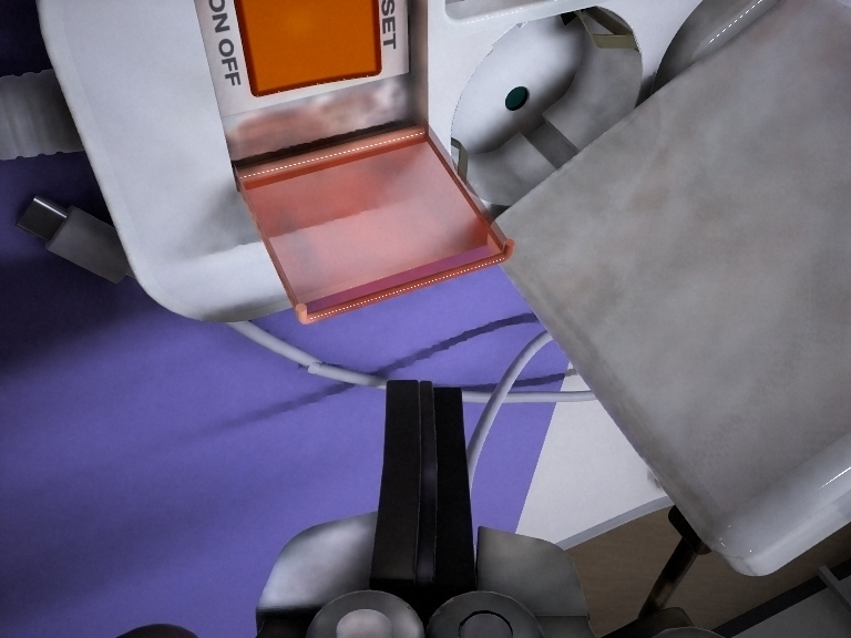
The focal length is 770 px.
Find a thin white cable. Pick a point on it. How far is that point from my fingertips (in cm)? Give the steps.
Where the fingertips would meet: pixel (425, 438), depth: about 12.0 cm
Thin white cable: pixel (112, 263), depth: about 15.7 cm
Ahead = object depth - fingertip depth = 15.7 - 12.0 = 3.7 cm
Right of the fingertips: about -6.4 cm
Down from the fingertips: about -3.0 cm
Distance = sqrt(ahead^2 + right^2 + down^2) = sqrt(3.7^2 + (-6.4)^2 + (-3.0)^2) = 8.0 cm
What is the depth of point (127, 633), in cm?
7.4
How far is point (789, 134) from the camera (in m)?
0.122
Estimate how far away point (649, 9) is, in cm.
13.1
